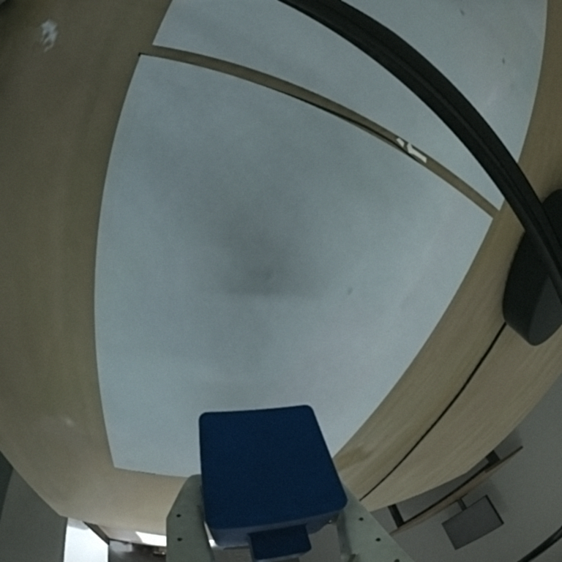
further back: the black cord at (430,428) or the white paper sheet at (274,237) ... black cord
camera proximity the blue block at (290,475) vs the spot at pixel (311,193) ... blue block at (290,475)
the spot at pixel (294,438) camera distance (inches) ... 3.3
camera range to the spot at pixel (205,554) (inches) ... 2.0
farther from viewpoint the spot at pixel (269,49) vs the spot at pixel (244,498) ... spot at pixel (269,49)
